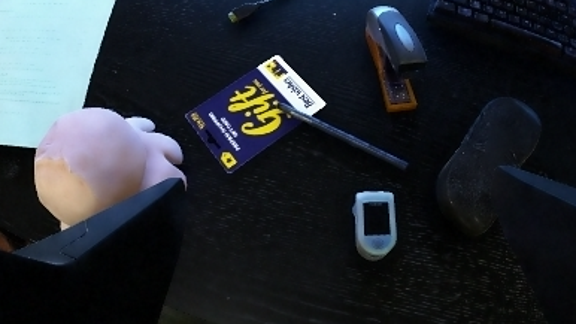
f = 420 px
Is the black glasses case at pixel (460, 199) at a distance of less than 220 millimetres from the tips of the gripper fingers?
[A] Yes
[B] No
[B] No
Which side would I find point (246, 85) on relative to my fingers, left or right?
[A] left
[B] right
[A] left
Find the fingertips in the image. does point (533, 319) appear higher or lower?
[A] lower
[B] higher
[A] lower
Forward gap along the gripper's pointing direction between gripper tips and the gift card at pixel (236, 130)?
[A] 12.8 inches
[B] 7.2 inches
[A] 12.8 inches
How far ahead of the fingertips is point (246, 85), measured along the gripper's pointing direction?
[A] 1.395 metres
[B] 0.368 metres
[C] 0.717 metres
[B] 0.368 metres
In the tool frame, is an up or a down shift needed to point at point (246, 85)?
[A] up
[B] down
[B] down
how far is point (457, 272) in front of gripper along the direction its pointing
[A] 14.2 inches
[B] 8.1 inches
[B] 8.1 inches
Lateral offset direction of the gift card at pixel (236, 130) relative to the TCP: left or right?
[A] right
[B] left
[B] left
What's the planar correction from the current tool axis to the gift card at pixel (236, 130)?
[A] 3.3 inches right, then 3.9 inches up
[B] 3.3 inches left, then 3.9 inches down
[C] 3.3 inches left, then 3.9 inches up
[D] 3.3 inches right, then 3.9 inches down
[B] 3.3 inches left, then 3.9 inches down
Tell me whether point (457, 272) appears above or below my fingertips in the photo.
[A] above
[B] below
[B] below
